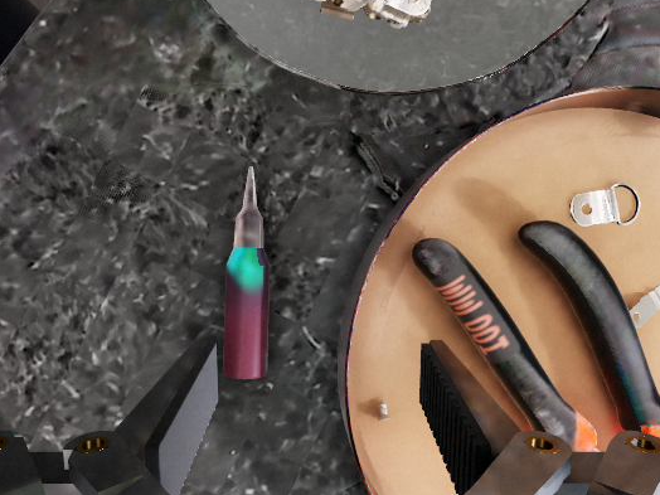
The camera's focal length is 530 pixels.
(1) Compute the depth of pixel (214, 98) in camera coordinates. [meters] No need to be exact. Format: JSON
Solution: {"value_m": 0.22}
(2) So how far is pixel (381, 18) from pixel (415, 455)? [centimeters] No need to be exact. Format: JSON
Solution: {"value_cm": 18}
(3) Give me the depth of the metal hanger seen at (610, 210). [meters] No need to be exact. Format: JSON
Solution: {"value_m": 0.23}
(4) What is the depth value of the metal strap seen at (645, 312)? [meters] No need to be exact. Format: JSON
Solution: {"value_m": 0.23}
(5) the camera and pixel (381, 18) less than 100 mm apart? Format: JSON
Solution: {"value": false}
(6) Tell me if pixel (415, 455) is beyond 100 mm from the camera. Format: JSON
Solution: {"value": true}
